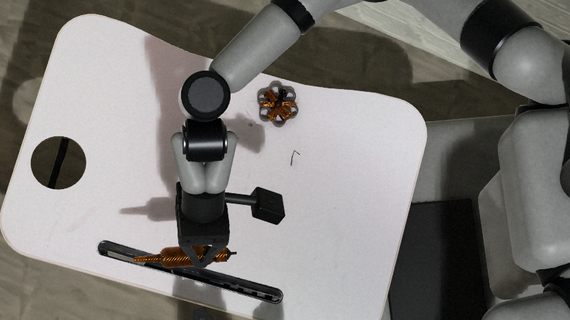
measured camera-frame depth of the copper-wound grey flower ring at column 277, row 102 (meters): 2.49
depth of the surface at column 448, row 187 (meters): 2.57
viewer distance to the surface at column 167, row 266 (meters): 2.25
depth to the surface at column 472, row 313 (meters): 2.51
